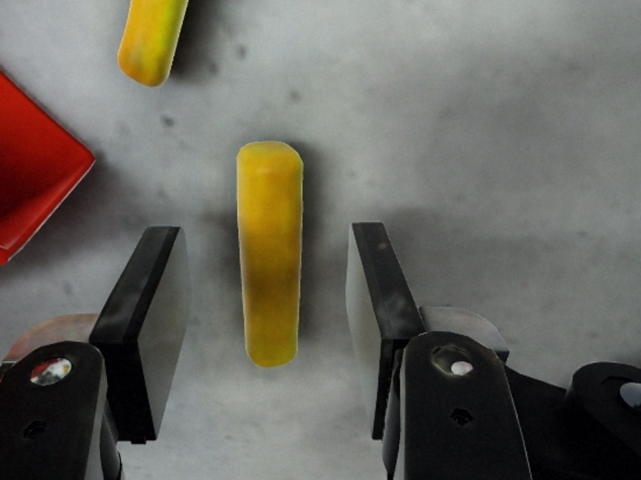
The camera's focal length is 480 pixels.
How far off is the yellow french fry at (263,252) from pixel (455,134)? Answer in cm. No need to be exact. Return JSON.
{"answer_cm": 5}
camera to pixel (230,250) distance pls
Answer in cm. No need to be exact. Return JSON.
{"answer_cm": 12}
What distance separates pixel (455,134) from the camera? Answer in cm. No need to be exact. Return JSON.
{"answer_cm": 11}
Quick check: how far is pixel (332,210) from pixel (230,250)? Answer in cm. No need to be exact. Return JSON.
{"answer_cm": 3}
